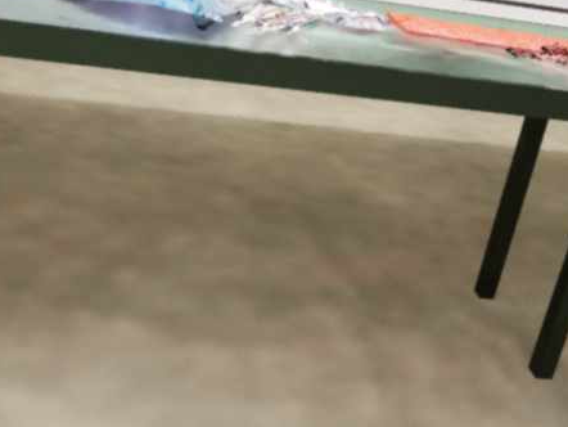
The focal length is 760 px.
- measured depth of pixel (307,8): 107.9 centimetres
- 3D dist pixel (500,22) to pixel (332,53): 56.5 centimetres
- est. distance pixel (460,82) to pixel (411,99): 6.0 centimetres
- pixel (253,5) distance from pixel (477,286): 119.9 centimetres
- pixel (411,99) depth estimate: 87.7 centimetres
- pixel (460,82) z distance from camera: 87.7 centimetres
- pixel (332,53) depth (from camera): 87.1 centimetres
